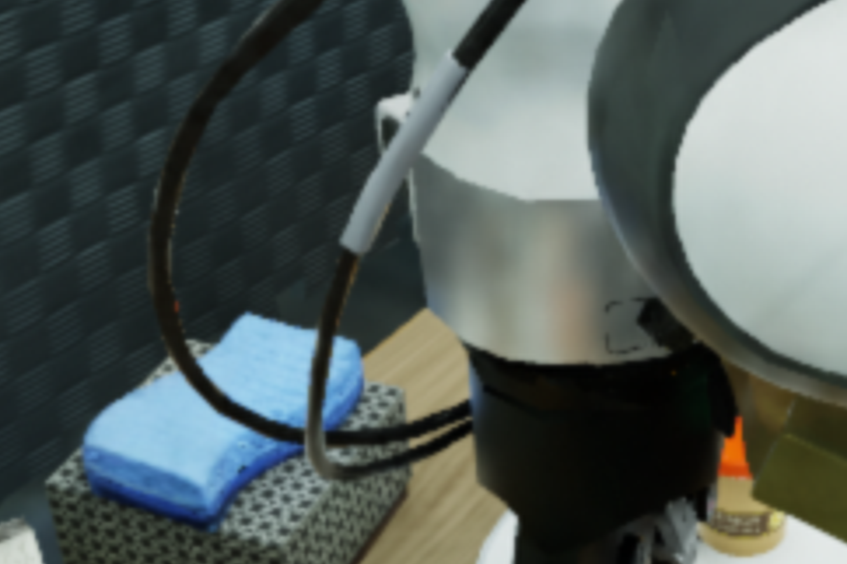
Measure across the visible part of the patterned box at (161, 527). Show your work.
Physical size ≈ 12.6 cm
Edge pixels: (52, 513), (356, 553)
Apparent size = √((356 - 52)² + (553 - 513)²) = 307 px
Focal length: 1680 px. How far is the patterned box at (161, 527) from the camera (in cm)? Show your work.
Distance from the camera = focal length · physical size / apparent size = 1680 · 12.6 / 307 = 69.0 cm
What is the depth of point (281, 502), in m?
0.67
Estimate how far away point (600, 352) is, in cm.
40.0
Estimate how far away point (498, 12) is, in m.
0.31
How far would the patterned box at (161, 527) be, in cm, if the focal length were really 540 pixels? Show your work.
Distance from the camera = focal length · physical size / apparent size = 540 · 12.6 / 307 = 22.2 cm
